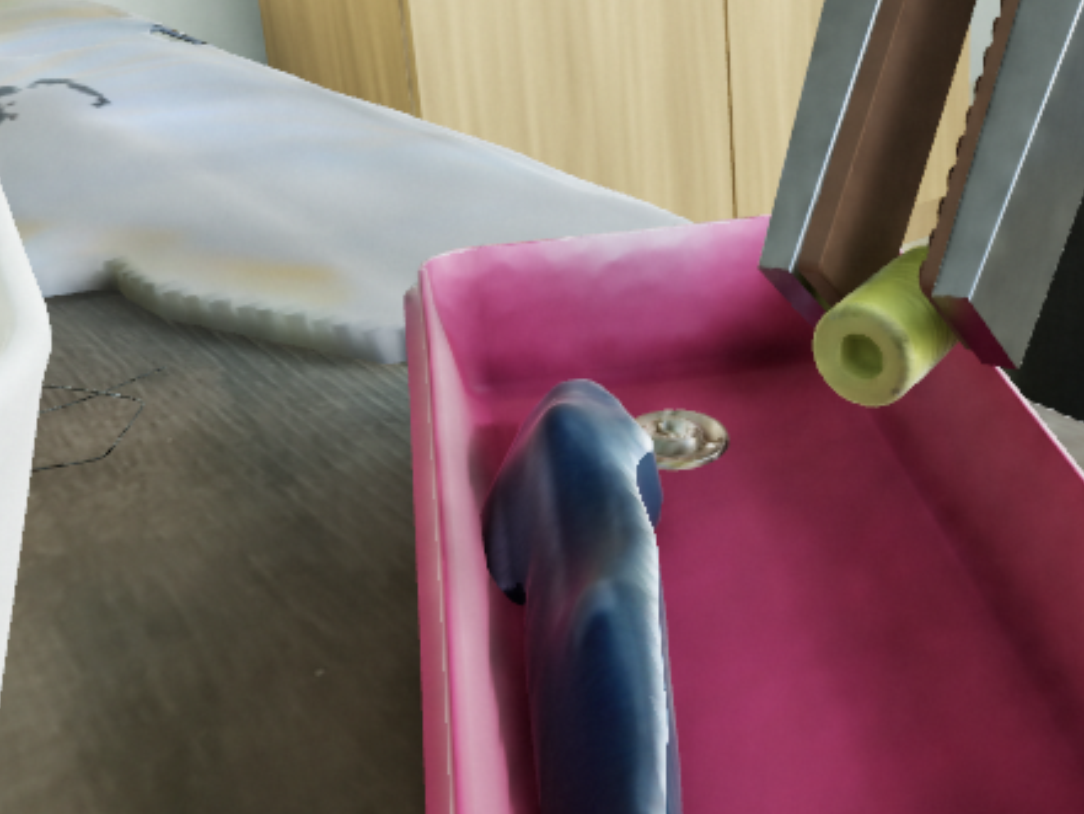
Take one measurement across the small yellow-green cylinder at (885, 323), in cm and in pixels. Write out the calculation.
Physical span ~ 1.3 cm
Edges: (856, 287), (924, 373)
Apparent span = sqrt((924 - 856)**2 + (373 - 287)**2) = 110 px
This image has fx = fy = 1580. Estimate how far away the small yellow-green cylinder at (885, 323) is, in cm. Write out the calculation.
Depth = focal length * physical span / apparent span = 1580 * 1.3 / 110 = 18.7 cm
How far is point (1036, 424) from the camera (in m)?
0.215
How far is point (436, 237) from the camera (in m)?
0.399
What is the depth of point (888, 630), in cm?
22.0
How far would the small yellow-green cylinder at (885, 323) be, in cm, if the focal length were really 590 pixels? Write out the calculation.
Depth = focal length * physical span / apparent span = 590 * 1.3 / 110 = 7.0 cm
